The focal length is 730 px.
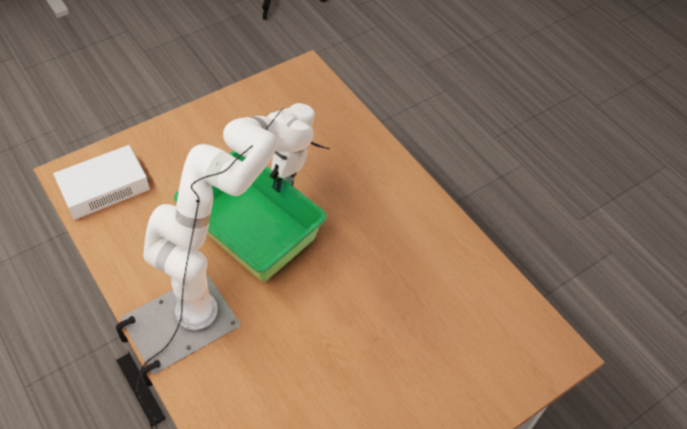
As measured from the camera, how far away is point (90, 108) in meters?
3.695

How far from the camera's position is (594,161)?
142.16 inches

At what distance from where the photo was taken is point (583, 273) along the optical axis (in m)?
3.229

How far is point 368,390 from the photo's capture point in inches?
82.65

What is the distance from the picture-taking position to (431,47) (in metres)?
4.056

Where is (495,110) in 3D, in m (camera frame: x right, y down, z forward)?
(0.783, -0.537, 3.791)

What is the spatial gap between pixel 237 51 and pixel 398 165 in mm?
1740

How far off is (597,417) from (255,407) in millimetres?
1484

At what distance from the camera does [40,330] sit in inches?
117.24

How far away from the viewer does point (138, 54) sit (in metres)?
3.933

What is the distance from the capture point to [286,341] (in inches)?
85.84

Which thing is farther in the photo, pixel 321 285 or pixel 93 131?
pixel 93 131

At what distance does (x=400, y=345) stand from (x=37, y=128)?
2335 mm

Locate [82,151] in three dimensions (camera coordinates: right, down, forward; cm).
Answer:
(-91.2, -22.2, 257.6)

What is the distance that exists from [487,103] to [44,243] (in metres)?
2.254

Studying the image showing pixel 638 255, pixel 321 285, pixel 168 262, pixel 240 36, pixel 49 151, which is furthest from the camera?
pixel 240 36

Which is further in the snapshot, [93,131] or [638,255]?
[93,131]
